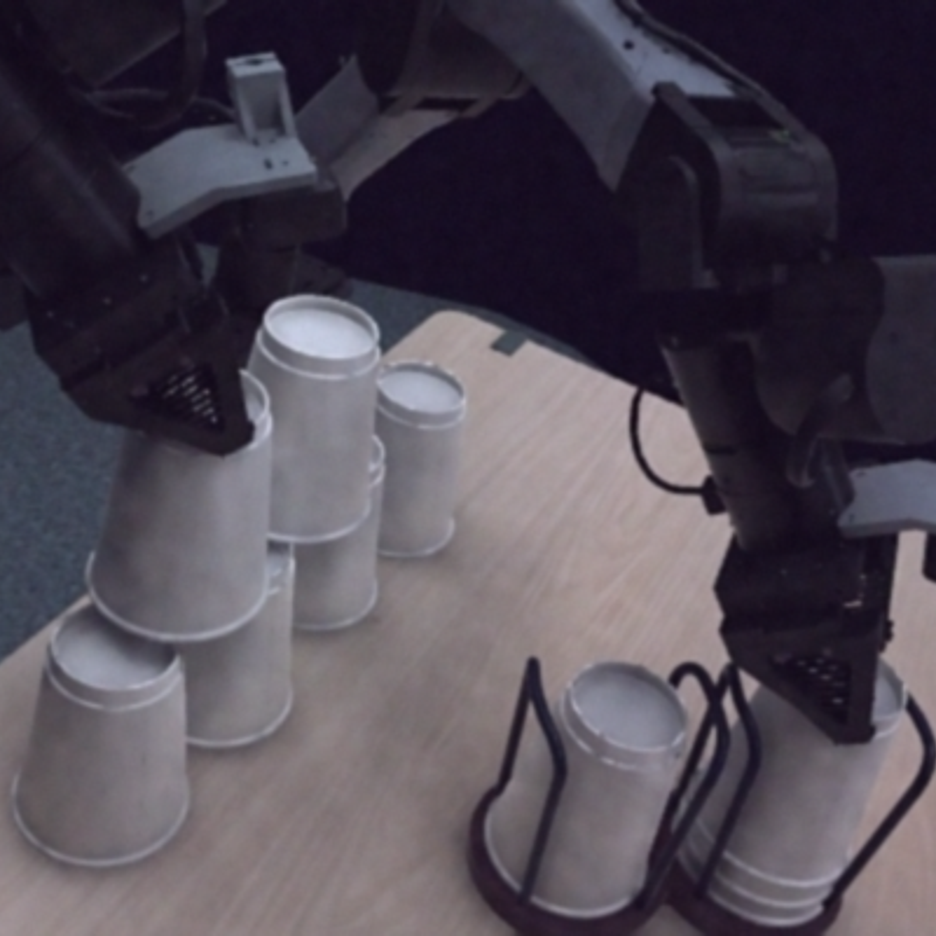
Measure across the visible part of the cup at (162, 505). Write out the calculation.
True size ≈ 7.3 cm
Edge pixels: (105, 504), (268, 507)
Apparent size = sqrt((268 - 105)^2 + (507 - 504)^2) = 163 px
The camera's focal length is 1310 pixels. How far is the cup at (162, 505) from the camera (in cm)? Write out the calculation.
Distance = focal length * true size / apparent size = 1310 * 7.3 / 163 = 58.7 cm
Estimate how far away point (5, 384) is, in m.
2.028
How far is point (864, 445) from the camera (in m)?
2.134
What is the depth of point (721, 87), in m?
0.582
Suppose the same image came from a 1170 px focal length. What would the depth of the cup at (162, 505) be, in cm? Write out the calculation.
Distance = focal length * true size / apparent size = 1170 * 7.3 / 163 = 52.4 cm
